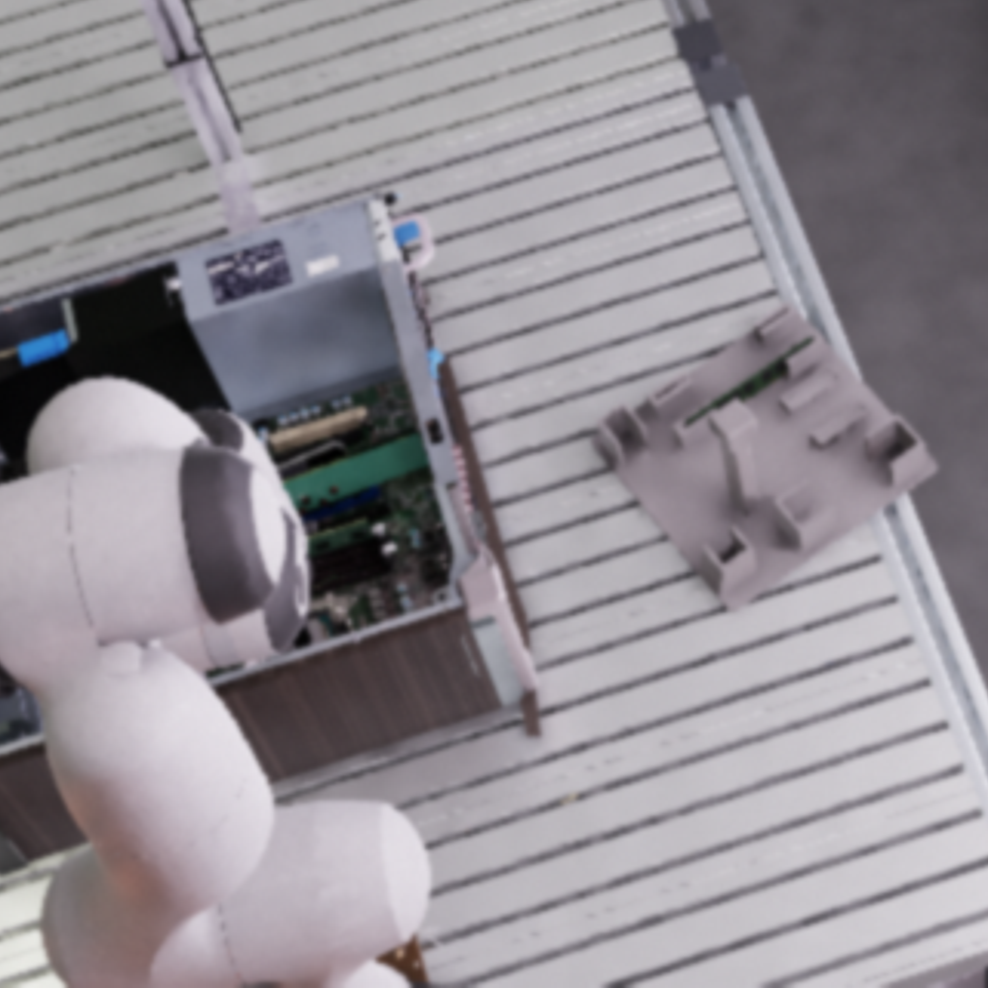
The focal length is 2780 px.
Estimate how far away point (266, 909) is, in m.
1.792
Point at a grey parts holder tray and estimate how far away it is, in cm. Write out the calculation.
Position in the image: (706, 478)
Edge pixels: (656, 522), (861, 379)
Span in pixels = √((861 − 656)² + (522 − 379)²) = 250 px
Real span ≈ 21.9 cm
Distance = focal length × real span / span in pixels = 2780 × 21.9 / 250 = 243.5 cm
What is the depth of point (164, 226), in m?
2.559
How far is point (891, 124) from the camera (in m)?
3.544
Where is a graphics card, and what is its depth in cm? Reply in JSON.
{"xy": [324, 472], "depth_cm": 231.6}
